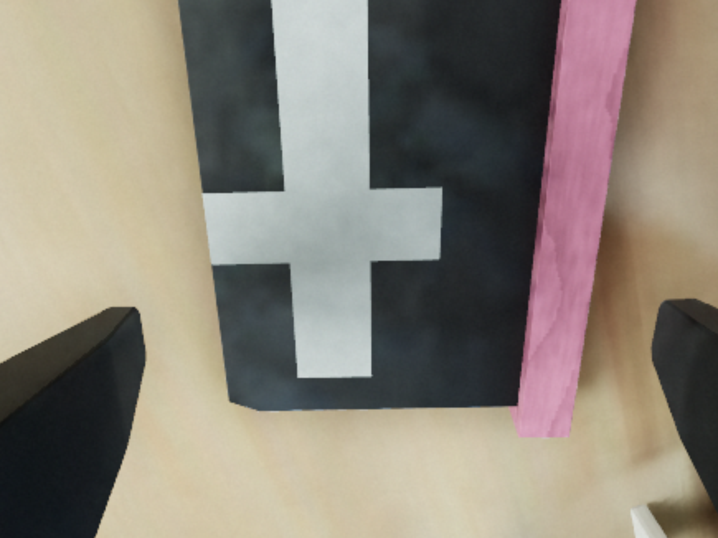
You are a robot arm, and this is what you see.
Query: Which has the larger distance to the camera, the spot at x=533, y=146 or the spot at x=413, y=406? Answer in a sentence.
Result: The spot at x=413, y=406 lies farther out.
Query: What distance is there between the spot at x=679, y=517 and the spot at x=533, y=146? Answer in a sentence.
Result: The distance is about 106 mm.
Query: Between the spot at x=413, y=406 and the spot at x=76, y=453, what's the distance? Answer in a sentence.
Result: The distance is about 68 mm.
Query: Is the spot at x=165, y=449 further back in the scene than the spot at x=76, y=453?
Result: yes
Query: For this image, determine the depth of the spot at x=679, y=517. Tell me briefly.
Result: 167 mm or so.
Query: Measure the straight-line distance from the spot at x=165, y=487 to the spot at x=692, y=482. Tell me briefly.
Result: Around 119 mm.
